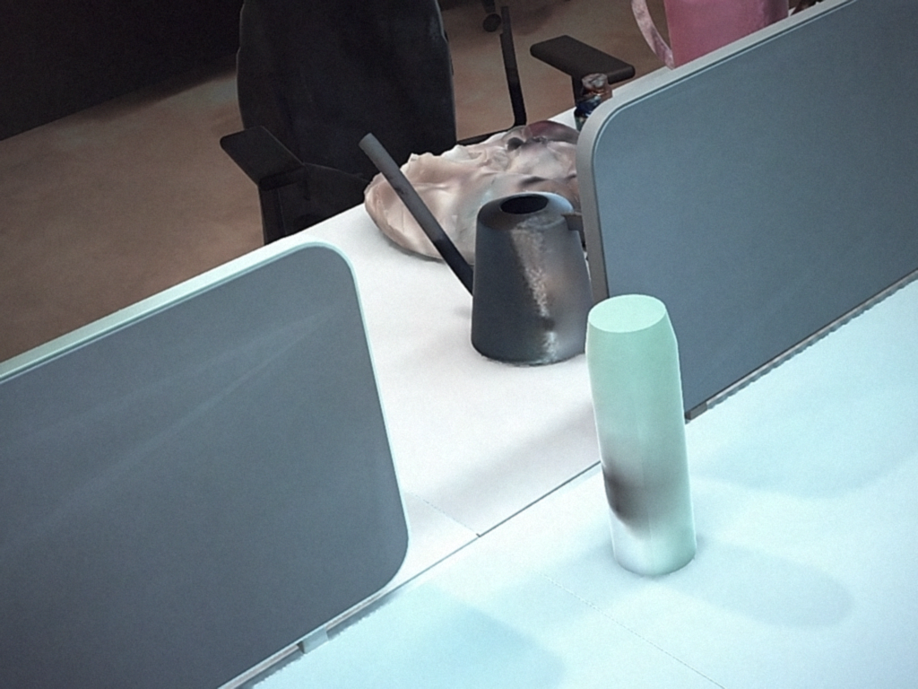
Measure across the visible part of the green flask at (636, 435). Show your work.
Actual span ≈ 7.0 cm
Edge pixels: (598, 439), (685, 431)
Span in the image = √((685 - 598)² + (439 - 431)²) = 87 px
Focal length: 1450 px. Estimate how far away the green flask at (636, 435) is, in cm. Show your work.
Distance from the camera = focal length · actual span / span in the image = 1450 · 7.0 / 87 = 116.7 cm
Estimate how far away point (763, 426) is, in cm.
136.9
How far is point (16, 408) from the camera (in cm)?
96.5
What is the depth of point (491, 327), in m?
1.54
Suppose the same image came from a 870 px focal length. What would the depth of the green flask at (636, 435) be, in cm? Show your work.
Distance from the camera = focal length · actual span / span in the image = 870 · 7.0 / 87 = 70.0 cm
